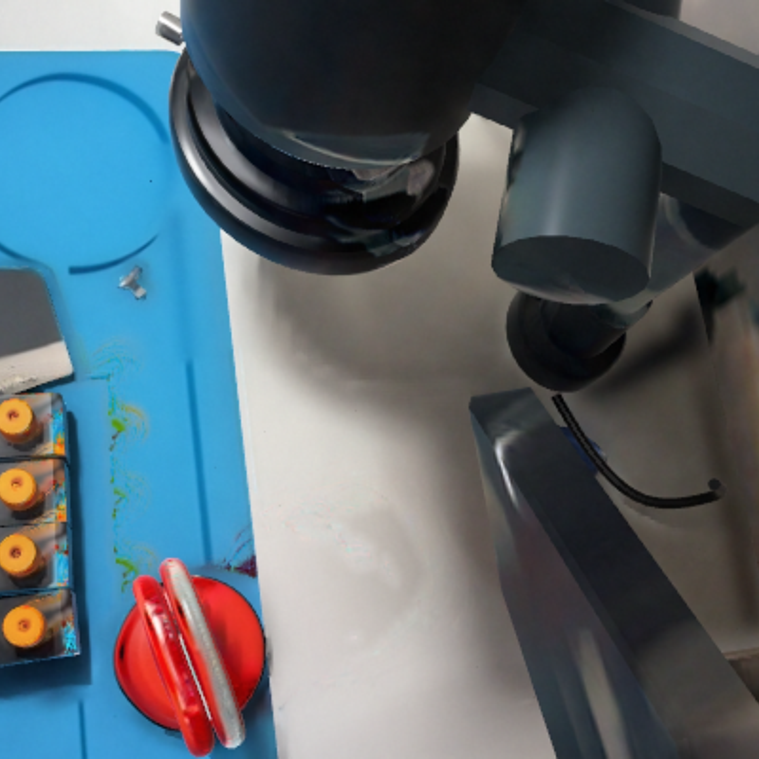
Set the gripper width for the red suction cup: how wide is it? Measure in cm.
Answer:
5.5
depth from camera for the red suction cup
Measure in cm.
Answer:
31.3
